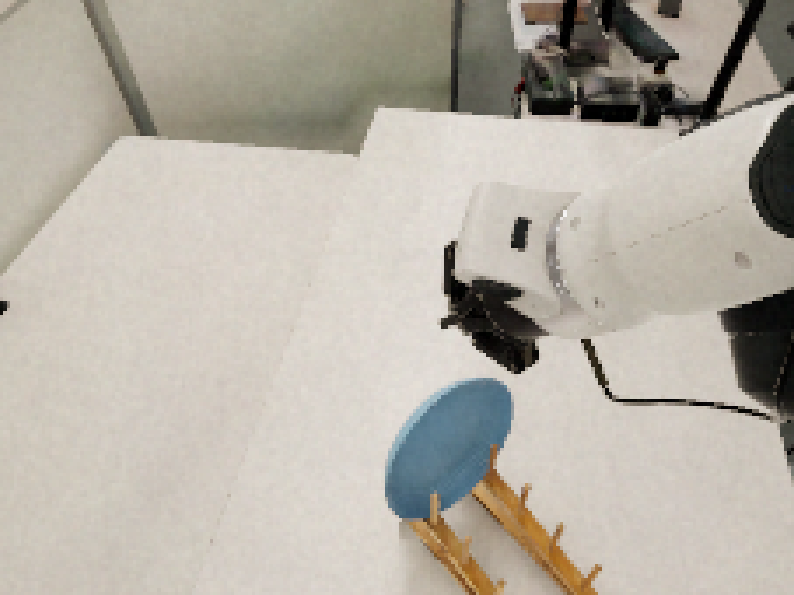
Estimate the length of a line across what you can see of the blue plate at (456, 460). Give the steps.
Physical span ~ 19.8 cm
Opposite edges: (388, 503), (507, 385)
Span in the image = sqrt((507 - 388)**2 + (503 - 385)**2) = 168 px
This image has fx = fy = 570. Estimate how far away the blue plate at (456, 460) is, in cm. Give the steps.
Distance from the camera = focal length * physical span / span in the image = 570 * 19.8 / 168 = 67.2 cm
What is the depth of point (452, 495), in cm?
73.4
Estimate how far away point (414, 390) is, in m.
0.929
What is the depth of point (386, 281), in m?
1.080
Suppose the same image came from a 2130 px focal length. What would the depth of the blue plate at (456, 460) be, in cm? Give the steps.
Distance from the camera = focal length * physical span / span in the image = 2130 * 19.8 / 168 = 251.0 cm
